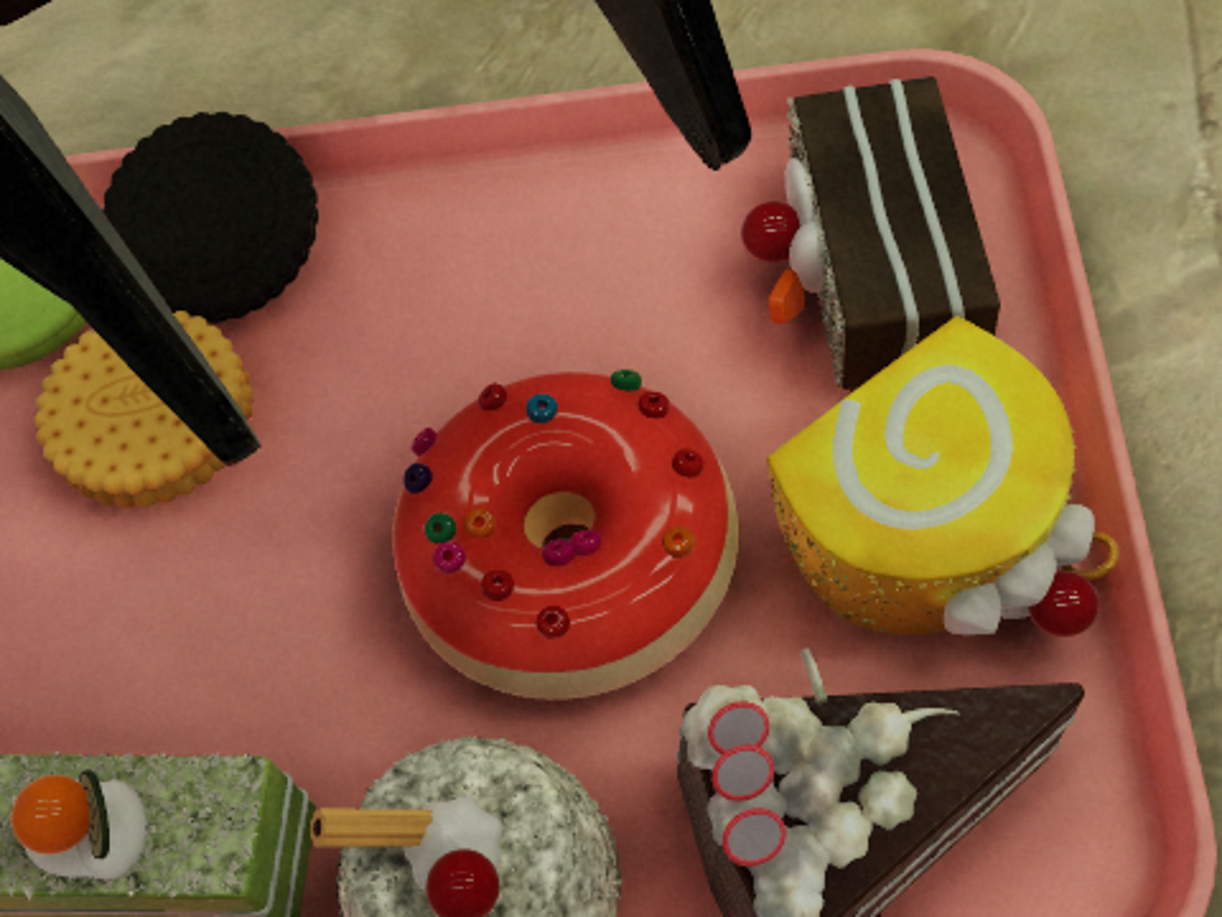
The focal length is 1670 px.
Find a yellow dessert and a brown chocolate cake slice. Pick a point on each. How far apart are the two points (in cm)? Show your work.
Yellow dessert: at (912, 487), depth ≈ 31.7 cm
Brown chocolate cake slice: at (925, 778), depth ≈ 29.2 cm
Gap across the image ≈ 5.0 cm
Depth gap = 31.7 − 29.2 = 2.5 cm
Straight-line distance = √(gap across the image² + depth gap²) = √(5.0² + 2.5²) = 5.6 cm
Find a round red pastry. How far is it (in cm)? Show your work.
Pixel: (459, 477)
Edges: (395, 565), (735, 505)
Span in pixels = √((735 − 395)² + (565 − 505)²) = 345 px
Physical span ≈ 6.8 cm
Depth = focal length × physical span ÷ span in pixels = 1670 × 6.8 ÷ 345 = 32.9 cm
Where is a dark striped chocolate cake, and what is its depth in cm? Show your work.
Pixel: (851, 205)
Edges: (761, 260), (969, 201)
Span in pixels = √((969 − 761)² + (260 − 201)²) = 216 px
Physical span ≈ 4.6 cm
Depth = focal length × physical span ÷ span in pixels = 1670 × 4.6 ÷ 216 = 35.6 cm
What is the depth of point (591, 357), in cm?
37.5
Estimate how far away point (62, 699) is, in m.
0.348
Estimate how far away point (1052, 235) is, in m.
0.367
